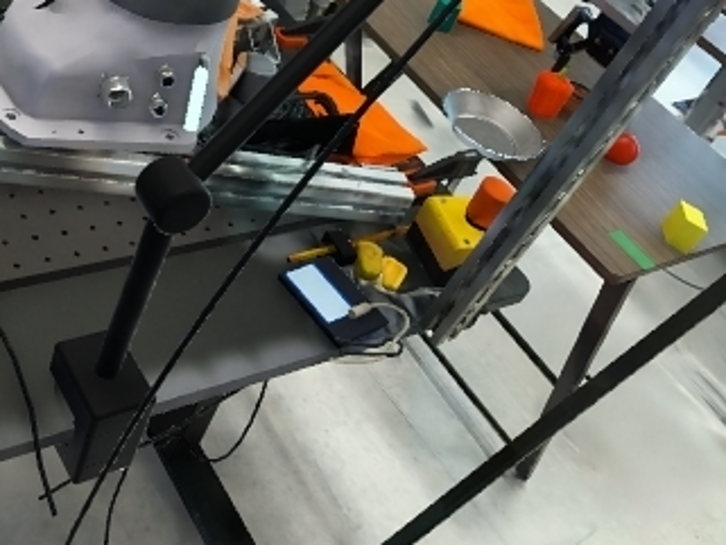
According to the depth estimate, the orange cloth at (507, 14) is 1389 millimeters from the camera.
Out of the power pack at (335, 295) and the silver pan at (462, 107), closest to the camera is the power pack.
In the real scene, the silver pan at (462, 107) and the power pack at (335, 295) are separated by 449 millimeters, point to point.
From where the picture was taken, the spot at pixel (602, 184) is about 1153 millimeters away.
